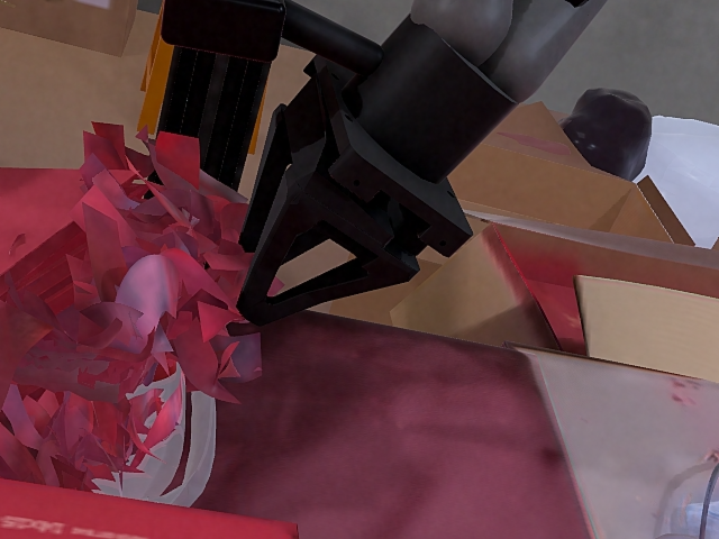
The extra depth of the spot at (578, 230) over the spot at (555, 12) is 75.7cm.
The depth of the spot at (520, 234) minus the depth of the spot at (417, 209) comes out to 61.7cm.
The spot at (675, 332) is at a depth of 73.9cm.
